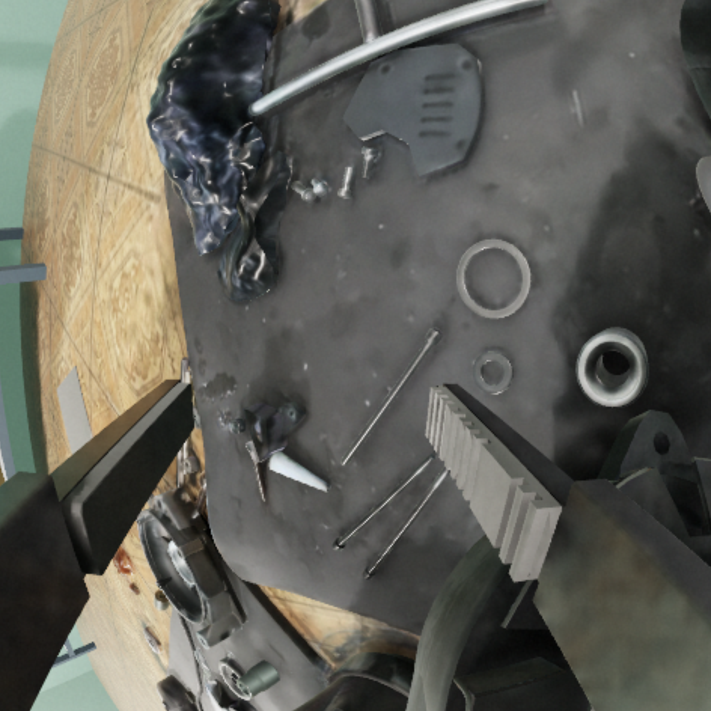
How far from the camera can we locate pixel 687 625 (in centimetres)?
2.3

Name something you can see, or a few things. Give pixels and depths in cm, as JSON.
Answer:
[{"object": "light grey hollow cylinder", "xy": [601, 383], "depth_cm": 13.6}, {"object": "black plastic bag", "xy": [228, 71], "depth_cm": 24.0}, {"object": "grey slotted cover", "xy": [439, 82], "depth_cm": 18.1}]

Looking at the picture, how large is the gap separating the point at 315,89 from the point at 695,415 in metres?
0.269

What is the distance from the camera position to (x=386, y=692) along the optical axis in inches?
8.15

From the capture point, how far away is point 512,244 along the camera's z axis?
18.0 cm

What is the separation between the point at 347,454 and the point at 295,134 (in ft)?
0.669

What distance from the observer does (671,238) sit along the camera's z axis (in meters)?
0.136

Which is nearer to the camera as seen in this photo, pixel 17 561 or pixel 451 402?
pixel 17 561

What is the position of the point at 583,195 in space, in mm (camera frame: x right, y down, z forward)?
(97, -70, 156)

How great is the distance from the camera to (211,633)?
33.1 centimetres

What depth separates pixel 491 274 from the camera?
18.8cm

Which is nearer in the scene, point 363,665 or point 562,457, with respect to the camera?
point 562,457

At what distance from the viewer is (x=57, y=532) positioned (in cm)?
3.9

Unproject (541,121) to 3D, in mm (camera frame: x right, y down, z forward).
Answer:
(84, -107, 161)

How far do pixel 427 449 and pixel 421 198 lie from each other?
0.130 m

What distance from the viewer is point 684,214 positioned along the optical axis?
130mm

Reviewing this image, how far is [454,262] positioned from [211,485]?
0.265 m

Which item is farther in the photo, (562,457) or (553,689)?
(562,457)
